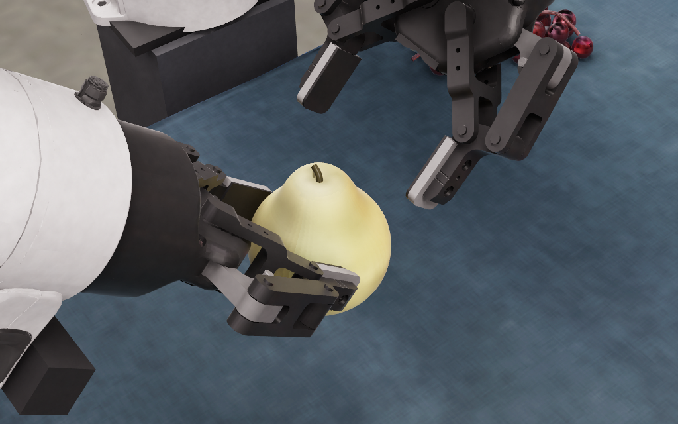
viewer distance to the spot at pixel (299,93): 61.3 cm
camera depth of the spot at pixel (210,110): 91.9 cm
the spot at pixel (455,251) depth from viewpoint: 81.1 cm
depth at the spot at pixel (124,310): 78.3 cm
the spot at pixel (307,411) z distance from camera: 72.4 cm
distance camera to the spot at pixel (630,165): 86.5 cm
